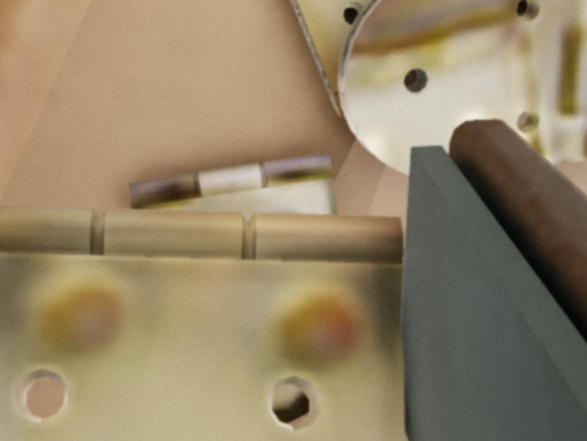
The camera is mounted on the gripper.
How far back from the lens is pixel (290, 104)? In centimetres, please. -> 18.8 centimetres
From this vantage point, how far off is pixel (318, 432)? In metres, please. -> 0.078 metres
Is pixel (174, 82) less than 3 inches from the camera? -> nope
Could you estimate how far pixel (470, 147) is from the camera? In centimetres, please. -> 7.3 centimetres
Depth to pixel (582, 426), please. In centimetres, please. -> 4.8 centimetres
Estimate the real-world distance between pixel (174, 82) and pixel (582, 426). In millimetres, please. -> 144 millimetres
